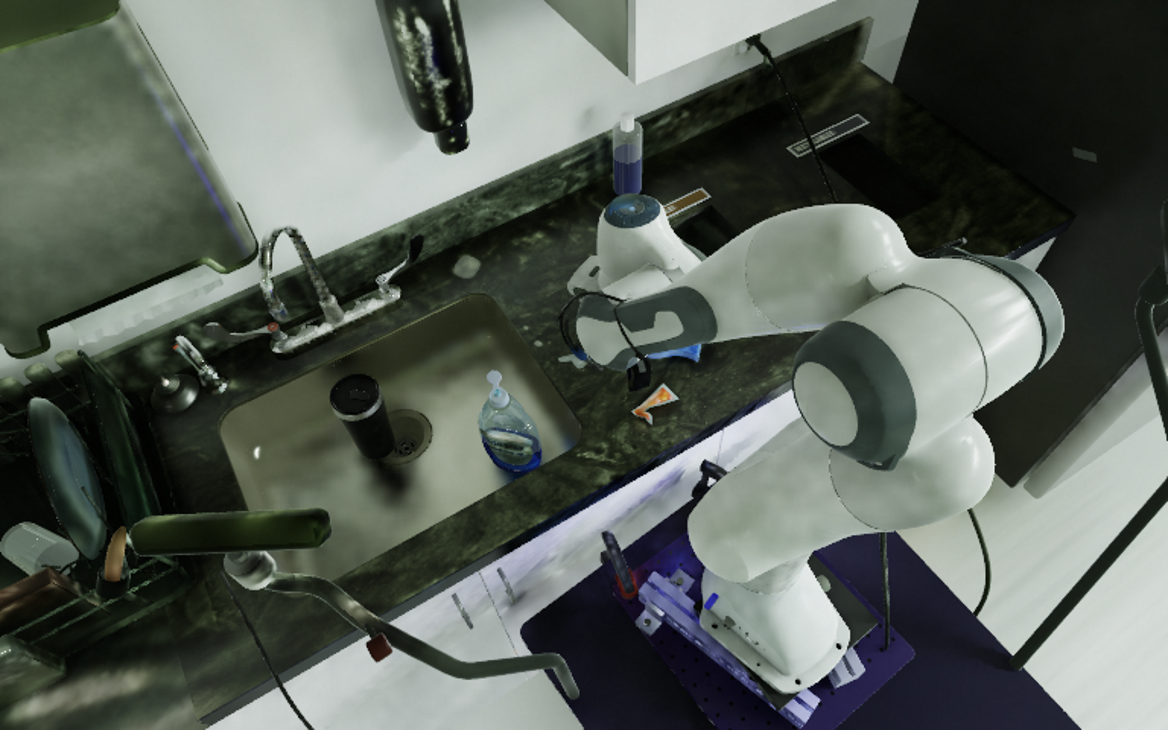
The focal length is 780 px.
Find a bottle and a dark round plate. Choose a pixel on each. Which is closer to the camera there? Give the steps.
Bottle: pixel (513, 435), depth ≈ 128.8 cm
Dark round plate: pixel (57, 457), depth ≈ 99.4 cm
Comparison: 99.4 < 128.8
Closer: dark round plate
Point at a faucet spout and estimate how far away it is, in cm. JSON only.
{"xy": [263, 254], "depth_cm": 114.3}
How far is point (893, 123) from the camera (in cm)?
167.4
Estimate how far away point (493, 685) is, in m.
1.684
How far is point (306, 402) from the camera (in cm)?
144.1
